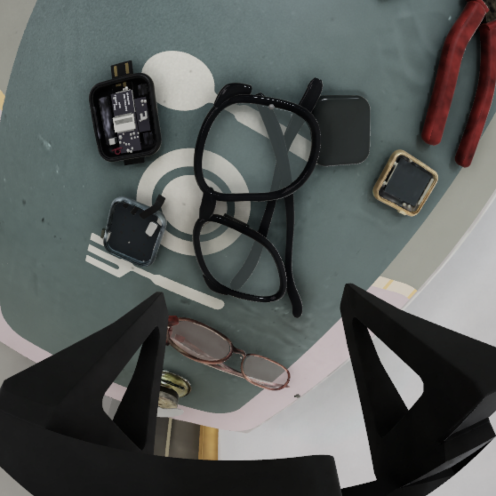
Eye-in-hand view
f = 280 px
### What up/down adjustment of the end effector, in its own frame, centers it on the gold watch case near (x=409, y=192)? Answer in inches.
The up/down move of the end effector in its own frame that lines it up with the gold watch case near (x=409, y=192) is 0.9 inches up.

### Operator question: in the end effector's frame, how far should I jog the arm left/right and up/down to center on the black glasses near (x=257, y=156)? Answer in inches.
Move the gripper 0.2 inches right and 1.8 inches up.

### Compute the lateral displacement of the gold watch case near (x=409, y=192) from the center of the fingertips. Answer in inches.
4.1 inches right, approximately.

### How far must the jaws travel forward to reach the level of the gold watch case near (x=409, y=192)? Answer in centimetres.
Roughly 6.5 centimetres ahead of the tips.

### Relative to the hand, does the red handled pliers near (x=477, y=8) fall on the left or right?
That's right.

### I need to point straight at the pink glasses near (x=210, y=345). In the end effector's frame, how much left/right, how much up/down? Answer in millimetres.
In the gripper frame, pointing the fingers straight at the pink glasses near (x=210, y=345) calls for a shift of 35 millimetres left and 103 millimetres down.

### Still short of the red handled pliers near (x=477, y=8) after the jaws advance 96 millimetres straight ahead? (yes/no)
No

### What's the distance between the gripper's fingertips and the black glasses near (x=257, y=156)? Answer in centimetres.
Something like 7.7 centimetres.

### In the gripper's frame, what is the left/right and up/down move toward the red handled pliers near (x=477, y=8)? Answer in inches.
The sideways and vertical offset from the gripper's axis to the red handled pliers near (x=477, y=8) is 5.6 inches right and 6.1 inches up.

